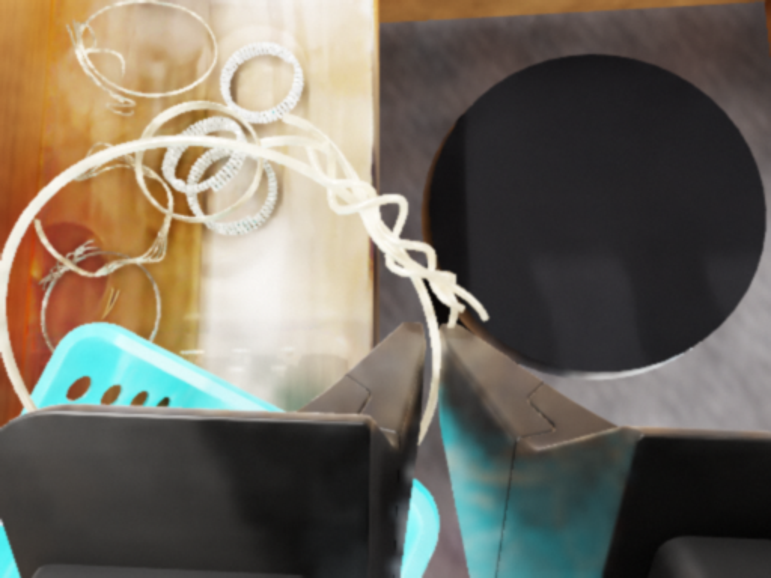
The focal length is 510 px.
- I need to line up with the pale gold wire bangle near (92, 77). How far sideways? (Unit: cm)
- Left 21.8 centimetres.
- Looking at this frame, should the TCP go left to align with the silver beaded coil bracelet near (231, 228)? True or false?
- True.
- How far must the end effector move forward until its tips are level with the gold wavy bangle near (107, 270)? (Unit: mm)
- 235 millimetres.
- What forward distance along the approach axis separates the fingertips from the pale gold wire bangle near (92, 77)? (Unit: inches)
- 10.8 inches.
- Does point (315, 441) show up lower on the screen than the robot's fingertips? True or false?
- True.
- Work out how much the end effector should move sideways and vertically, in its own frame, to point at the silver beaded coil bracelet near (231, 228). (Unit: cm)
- Left 12.6 centimetres / down 4.2 centimetres.
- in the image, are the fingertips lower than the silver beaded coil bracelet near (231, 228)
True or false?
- True.
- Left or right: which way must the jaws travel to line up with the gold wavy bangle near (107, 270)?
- Left.
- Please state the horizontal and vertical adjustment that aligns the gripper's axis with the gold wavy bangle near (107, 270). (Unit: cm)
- Left 21.2 centimetres / down 6.9 centimetres.
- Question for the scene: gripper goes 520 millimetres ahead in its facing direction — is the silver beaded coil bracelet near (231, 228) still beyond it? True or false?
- False.
